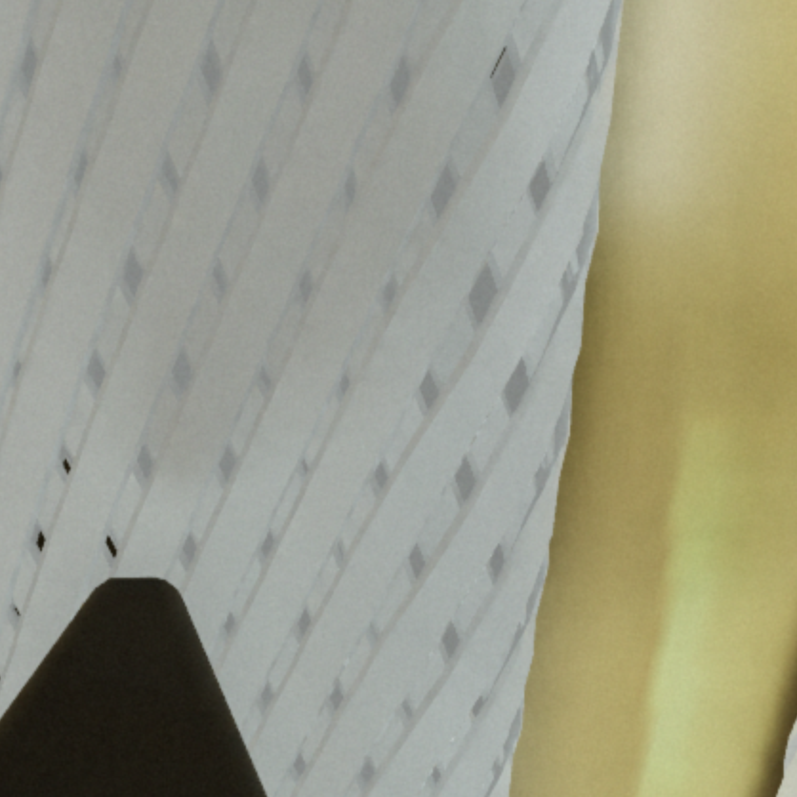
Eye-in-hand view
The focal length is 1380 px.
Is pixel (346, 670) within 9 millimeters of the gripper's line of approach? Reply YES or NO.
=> NO
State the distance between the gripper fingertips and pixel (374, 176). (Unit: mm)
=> 33
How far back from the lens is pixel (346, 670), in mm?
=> 105
